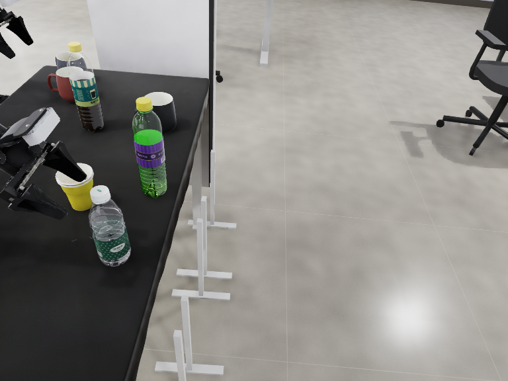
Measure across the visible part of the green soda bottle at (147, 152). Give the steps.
Real span: about 6.1 cm
Edges: (135, 154), (164, 151)
Span in pixels = sqrt((164 - 135)^2 + (154 - 151)^2) = 29 px
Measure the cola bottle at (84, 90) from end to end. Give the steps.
Real span: about 21.3 cm
Edges: (75, 52), (95, 130)
Span in pixels = sqrt((95 - 75)^2 + (130 - 52)^2) = 81 px
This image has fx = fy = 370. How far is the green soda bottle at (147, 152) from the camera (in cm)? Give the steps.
Distance from the camera = focal length * real span / span in pixels = 370 * 6.1 / 29 = 77.8 cm
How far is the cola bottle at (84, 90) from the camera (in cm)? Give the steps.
Distance from the camera = focal length * real span / span in pixels = 370 * 21.3 / 81 = 97.3 cm
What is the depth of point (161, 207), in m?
0.861
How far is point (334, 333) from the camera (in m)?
1.467
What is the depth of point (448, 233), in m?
1.946
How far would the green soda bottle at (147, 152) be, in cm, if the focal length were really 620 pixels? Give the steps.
Distance from the camera = focal length * real span / span in pixels = 620 * 6.1 / 29 = 130.4 cm
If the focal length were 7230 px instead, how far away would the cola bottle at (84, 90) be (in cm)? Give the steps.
Distance from the camera = focal length * real span / span in pixels = 7230 * 21.3 / 81 = 1901.2 cm
